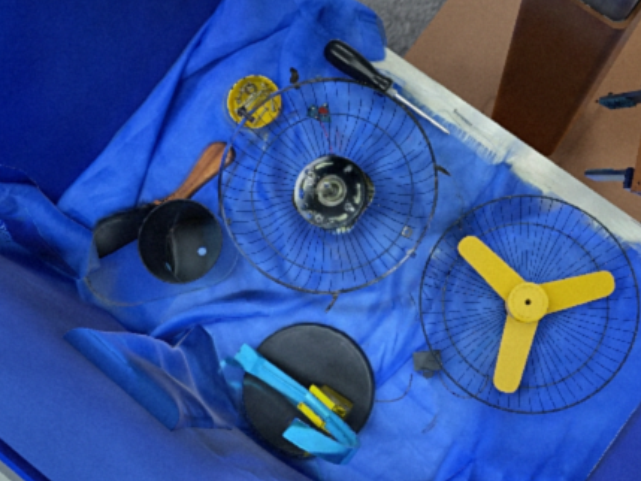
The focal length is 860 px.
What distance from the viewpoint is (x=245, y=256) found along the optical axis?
3.530 feet

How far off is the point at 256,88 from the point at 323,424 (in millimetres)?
473

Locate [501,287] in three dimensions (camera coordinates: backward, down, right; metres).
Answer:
(-1.101, 0.061, 0.234)

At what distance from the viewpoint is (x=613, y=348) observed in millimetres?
1081

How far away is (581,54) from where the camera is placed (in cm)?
111.3

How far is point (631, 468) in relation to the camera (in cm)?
93.7

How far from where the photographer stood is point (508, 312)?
110.2 cm

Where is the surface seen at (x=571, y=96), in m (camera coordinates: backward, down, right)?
(-1.261, -0.217, 0.377)

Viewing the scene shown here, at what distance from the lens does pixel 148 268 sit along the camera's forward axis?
3.558 feet

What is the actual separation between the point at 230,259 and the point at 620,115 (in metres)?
0.88

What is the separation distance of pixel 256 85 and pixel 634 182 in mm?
534

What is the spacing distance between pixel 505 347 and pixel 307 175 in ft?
1.12

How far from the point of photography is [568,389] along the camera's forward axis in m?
1.08

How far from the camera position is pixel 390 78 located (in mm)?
1175
